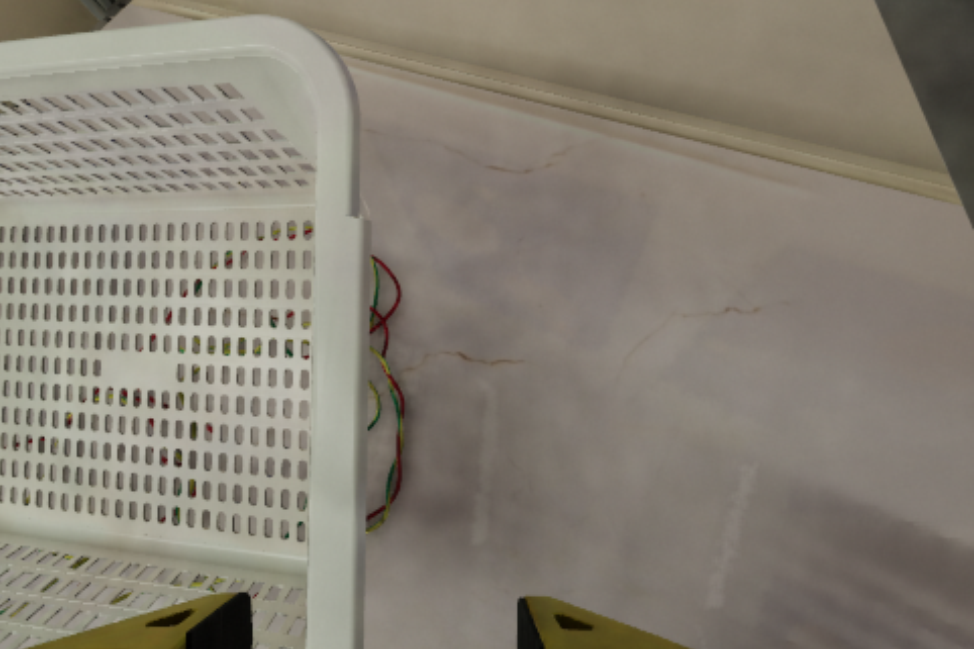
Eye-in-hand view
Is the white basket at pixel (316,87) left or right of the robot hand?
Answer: It's left for the white basket.
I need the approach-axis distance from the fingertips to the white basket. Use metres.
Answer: Still 0.058 meters.
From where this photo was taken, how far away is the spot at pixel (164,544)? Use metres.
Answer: 0.250 meters or so.
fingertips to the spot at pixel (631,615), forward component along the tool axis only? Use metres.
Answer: Around 0.150 meters forward.
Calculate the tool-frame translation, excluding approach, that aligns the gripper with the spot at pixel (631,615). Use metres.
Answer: Move the gripper 0.110 meters right and 0.140 meters down.
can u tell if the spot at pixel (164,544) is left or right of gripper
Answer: Left, that's it.
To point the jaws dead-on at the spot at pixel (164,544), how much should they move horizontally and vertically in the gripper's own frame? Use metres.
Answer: The alignment correction needed for the spot at pixel (164,544) in the end effector's frame is 0.149 meters left and 0.102 meters down.
